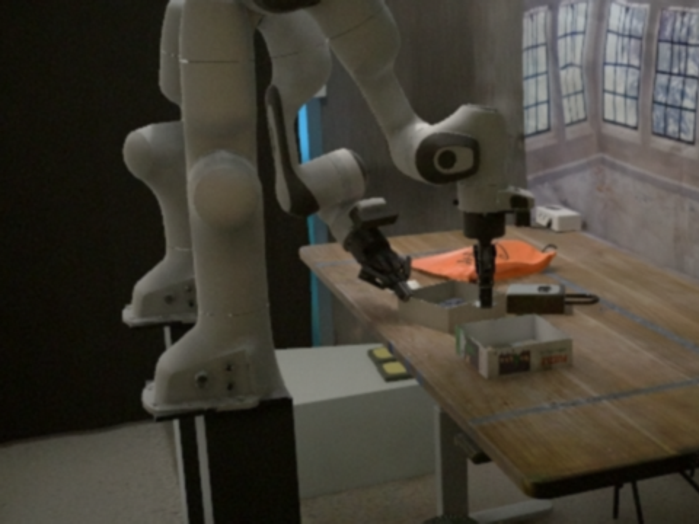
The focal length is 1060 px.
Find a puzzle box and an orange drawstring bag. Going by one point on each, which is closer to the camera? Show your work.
Puzzle box: pixel (538, 334), depth ≈ 190.8 cm
Orange drawstring bag: pixel (514, 253), depth ≈ 242.8 cm
Depths: 190.8 < 242.8
Closer to the camera: puzzle box
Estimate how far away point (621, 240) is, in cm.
263.4
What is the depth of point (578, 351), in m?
1.86
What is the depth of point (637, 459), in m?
1.43
